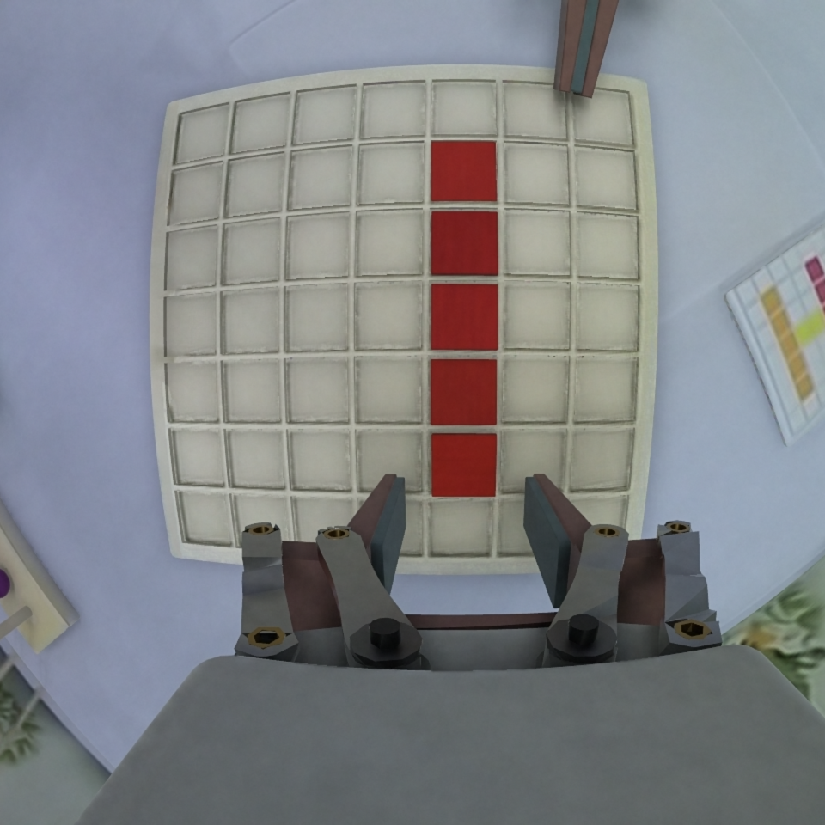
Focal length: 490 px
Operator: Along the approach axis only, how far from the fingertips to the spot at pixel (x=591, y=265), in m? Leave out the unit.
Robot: 0.025
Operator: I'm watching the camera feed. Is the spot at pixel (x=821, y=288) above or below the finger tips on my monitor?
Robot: above
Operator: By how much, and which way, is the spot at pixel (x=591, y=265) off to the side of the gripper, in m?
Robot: right: 0.052
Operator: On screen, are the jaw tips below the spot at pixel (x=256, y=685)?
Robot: no
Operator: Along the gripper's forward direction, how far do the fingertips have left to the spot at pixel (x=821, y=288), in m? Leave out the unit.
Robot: 0.025
